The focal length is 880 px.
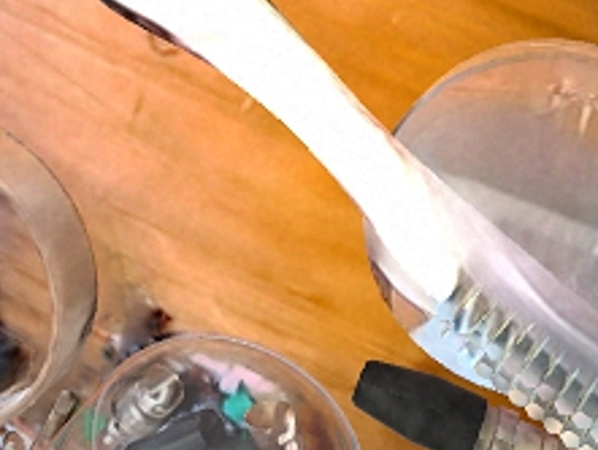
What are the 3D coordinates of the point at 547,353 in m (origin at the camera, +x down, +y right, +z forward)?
(0.022, 0.044, 0.155)

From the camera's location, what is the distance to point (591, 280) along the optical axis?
184 millimetres

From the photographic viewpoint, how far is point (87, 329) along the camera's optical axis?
223 mm

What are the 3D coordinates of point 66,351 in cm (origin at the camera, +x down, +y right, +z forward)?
(2.9, -5.4, 21.5)

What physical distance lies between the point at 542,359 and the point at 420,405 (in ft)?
0.154

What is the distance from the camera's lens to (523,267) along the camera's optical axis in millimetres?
158

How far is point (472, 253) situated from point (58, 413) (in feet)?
0.405

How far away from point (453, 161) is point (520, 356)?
1.86 inches

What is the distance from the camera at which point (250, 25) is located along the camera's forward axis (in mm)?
171

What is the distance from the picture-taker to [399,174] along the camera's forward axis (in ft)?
0.539

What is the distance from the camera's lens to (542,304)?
0.519 ft

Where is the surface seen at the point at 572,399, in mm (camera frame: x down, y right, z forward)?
(29, 46, 149)

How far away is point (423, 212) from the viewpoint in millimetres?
164

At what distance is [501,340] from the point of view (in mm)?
154

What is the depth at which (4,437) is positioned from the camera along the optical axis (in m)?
0.245

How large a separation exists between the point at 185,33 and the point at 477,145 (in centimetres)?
6.4
